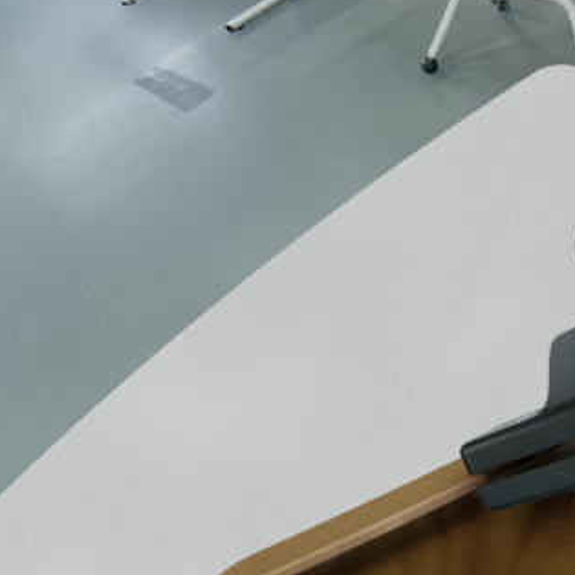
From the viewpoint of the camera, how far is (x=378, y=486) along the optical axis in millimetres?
375

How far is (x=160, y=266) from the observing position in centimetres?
172.4

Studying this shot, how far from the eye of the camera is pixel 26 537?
1.436 feet

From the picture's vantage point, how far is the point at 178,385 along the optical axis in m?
0.476

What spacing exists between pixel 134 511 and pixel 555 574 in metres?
0.347

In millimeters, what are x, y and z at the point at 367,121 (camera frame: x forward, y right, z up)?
(1832, 227, 497)

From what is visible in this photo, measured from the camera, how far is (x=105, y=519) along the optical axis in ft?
1.392

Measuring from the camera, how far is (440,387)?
404mm

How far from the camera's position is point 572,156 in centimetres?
49.9

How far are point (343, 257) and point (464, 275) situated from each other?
9.8cm

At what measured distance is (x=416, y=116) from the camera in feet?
5.850

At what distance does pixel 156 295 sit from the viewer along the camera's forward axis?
1.657 meters

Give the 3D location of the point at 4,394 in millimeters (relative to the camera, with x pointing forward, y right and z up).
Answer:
(1645, -800, -268)

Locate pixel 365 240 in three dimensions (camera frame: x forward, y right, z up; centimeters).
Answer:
(50.6, 6.2, 3.8)

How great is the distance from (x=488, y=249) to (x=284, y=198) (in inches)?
50.79

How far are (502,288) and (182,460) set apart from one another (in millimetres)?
261

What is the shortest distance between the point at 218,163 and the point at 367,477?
1648mm

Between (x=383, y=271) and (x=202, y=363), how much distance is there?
6.10 inches
